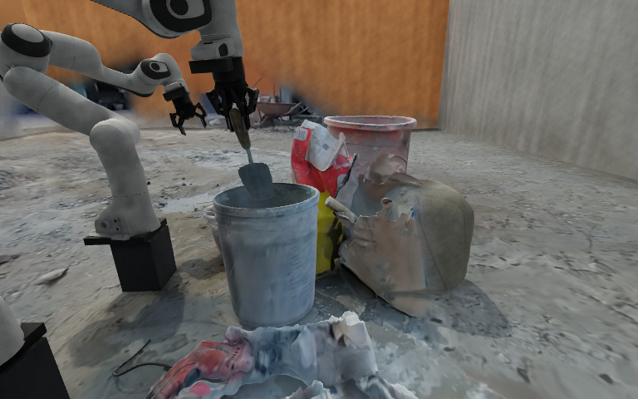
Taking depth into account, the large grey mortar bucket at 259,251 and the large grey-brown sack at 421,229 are 47.2 centimeters apart.
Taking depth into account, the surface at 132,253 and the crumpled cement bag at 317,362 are 78.6 centimeters apart.
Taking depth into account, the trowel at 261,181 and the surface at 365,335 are 49.4 centimeters apart.
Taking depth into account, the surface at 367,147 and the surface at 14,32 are 121.5 centimeters apart.
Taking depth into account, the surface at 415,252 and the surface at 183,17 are 83.0 centimeters apart.
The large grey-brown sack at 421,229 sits 91.9 centimeters from the camera.
